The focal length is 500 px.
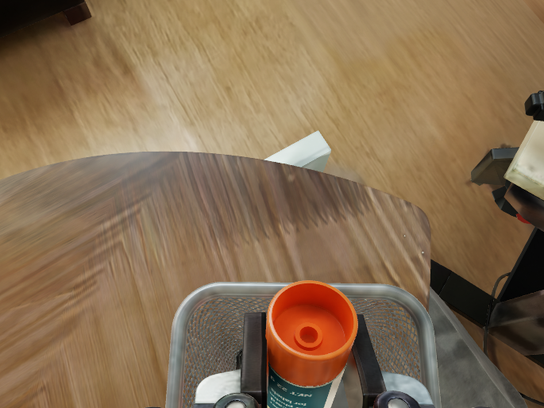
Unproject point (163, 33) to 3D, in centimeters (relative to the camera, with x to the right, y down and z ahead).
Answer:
(-33.1, -52.2, 154.5)

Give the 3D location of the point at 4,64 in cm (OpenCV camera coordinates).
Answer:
(-79.0, -41.1, 147.8)

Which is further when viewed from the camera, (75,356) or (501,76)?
(501,76)

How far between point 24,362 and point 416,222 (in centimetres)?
25.2

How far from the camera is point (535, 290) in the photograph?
46.54 inches

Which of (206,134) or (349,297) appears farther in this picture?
(206,134)

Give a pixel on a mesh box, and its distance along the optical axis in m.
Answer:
(179, 320), 0.193 m

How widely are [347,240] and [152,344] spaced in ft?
0.439

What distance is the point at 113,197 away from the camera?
1.077 ft

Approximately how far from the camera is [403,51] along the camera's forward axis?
1571 millimetres

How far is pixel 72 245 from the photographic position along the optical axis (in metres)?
0.317

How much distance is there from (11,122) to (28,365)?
4.308 feet

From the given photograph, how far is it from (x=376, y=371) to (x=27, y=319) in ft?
0.793

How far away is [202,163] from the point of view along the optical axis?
33.6cm

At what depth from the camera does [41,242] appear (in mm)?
318

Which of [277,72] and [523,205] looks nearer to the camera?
[523,205]

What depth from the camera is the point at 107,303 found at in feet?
1.000

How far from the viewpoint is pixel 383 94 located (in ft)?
4.971
